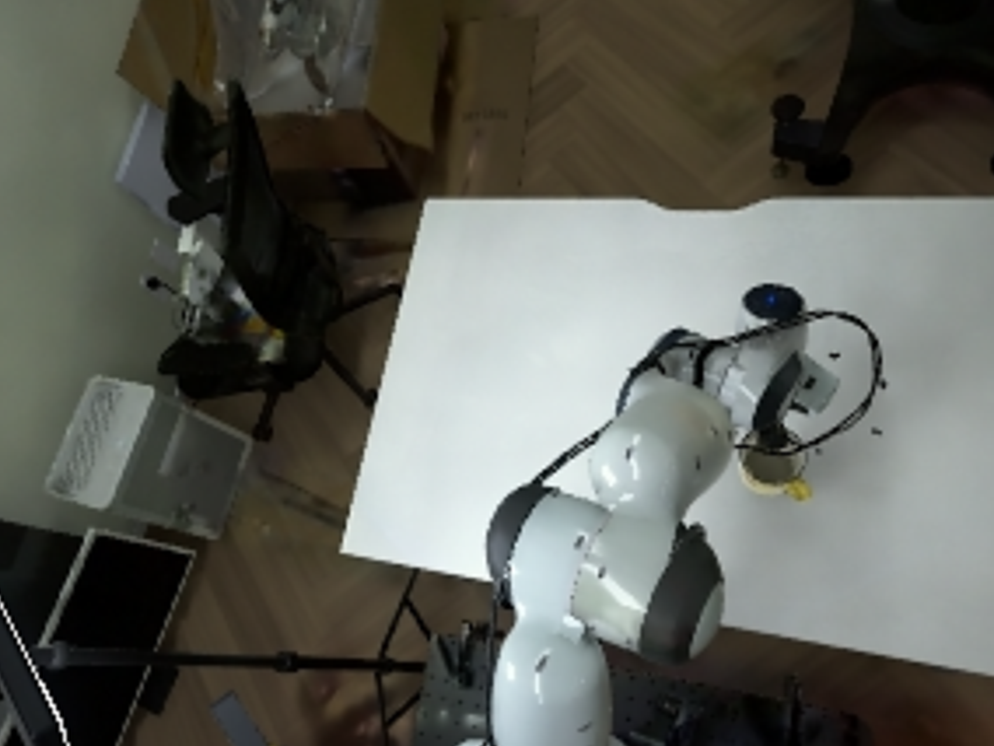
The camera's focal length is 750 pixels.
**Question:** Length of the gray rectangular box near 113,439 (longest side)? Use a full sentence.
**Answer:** At full length, the gray rectangular box near 113,439 measures close to 0.53 metres.

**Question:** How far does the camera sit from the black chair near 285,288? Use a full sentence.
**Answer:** From the viewpoint of this photo, the black chair near 285,288 is 1.81 metres away.

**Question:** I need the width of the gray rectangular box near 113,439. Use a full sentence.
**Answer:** The width of the gray rectangular box near 113,439 is about 0.35 metres.

